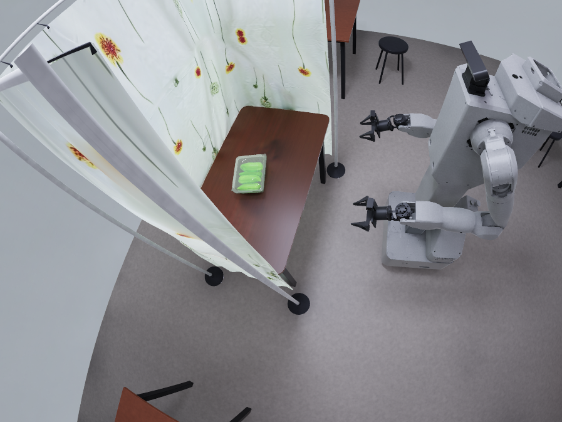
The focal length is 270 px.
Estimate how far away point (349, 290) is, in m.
1.800
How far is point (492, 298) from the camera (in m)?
1.541
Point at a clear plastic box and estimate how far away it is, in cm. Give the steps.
Location: (252, 165)
Opposite edges: (247, 193), (250, 154)
Size in the image = sqrt((250 - 247)**2 + (193 - 154)**2) = 39 px
Real size ~ 21.3 cm
Distance from the camera = focal length * real size / size in the image = 270 * 21.3 / 39 = 147.5 cm
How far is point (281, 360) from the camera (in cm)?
162.7
